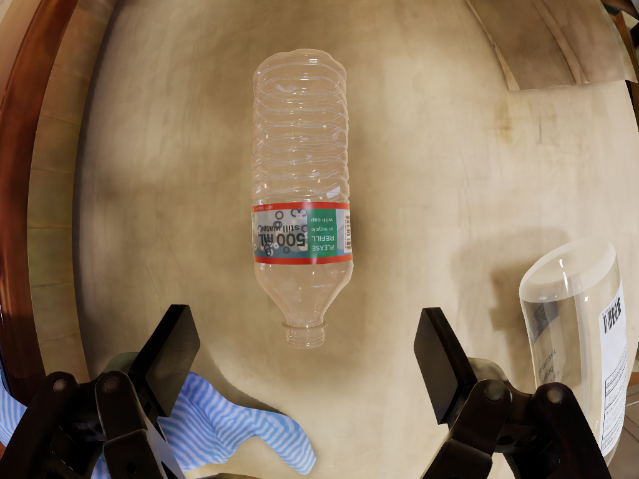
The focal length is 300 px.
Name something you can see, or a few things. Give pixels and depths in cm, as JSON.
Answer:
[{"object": "clear plastic bottle", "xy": [295, 151], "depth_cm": 16.3}]

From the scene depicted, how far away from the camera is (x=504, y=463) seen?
0.609ft

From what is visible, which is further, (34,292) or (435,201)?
(34,292)

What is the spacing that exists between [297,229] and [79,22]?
1.764 feet

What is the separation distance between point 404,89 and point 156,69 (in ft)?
0.87

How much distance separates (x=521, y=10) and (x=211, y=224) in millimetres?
352

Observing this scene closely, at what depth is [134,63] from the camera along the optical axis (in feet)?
0.90

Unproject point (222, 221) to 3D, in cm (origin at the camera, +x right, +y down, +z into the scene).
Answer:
(-8.2, -1.5, 24.2)

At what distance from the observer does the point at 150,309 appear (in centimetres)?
26.5

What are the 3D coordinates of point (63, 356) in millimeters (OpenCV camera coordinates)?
(-383, 175, 307)

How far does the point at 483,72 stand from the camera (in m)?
0.19

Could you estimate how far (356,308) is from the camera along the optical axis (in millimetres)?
218

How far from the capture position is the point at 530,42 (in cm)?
17.5

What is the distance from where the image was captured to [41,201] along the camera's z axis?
11.39 inches

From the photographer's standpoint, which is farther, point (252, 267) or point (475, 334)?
point (252, 267)

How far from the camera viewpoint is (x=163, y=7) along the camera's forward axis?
26.6cm

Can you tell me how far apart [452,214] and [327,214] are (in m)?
0.10

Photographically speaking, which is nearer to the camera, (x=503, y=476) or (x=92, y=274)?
(x=503, y=476)
